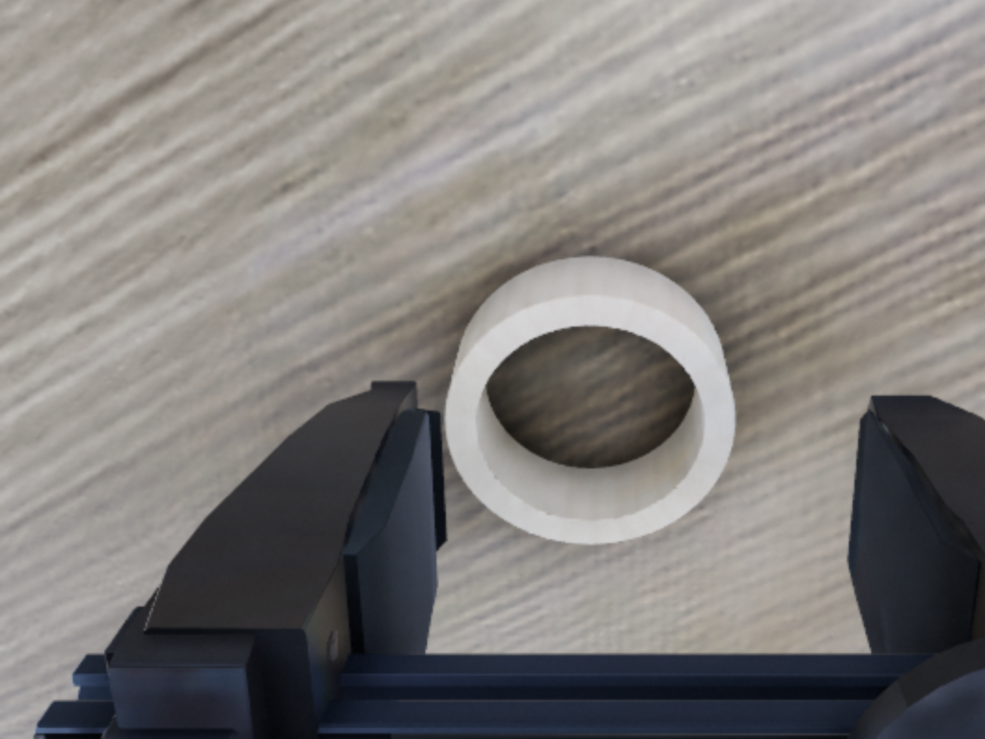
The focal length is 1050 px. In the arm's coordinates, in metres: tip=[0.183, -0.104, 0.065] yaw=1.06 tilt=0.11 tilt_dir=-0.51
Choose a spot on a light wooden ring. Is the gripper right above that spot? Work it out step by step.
Light wooden ring: pixel (696, 446)
Where the gripper would land: (635, 340)
Gap right in the picture ≈ 0.009 m
Gap up in the picture ≈ -0.011 m
Picture right, in the arm's axes = (cos(yaw), sin(yaw)) = (cos(1.06), sin(1.06)) = (0.489, 0.872)
Picture up, in the arm's axes = (-sin(yaw), cos(yaw)) = (-0.872, 0.489)
Move = gap right × picture right + gap up × picture up = 0.009 × (0.489, 0.872) + (-0.011) × (-0.872, 0.489) = (0.014, 0.002) m
Goal = tip + move = (0.183, -0.104) + (0.014, 0.002) = (0.197, -0.102) m
Length of the move = √(0.014² + 0.002²) = 0.014 m
Lined up (within 0.02 m)? 0.014 < 0.02, so yes
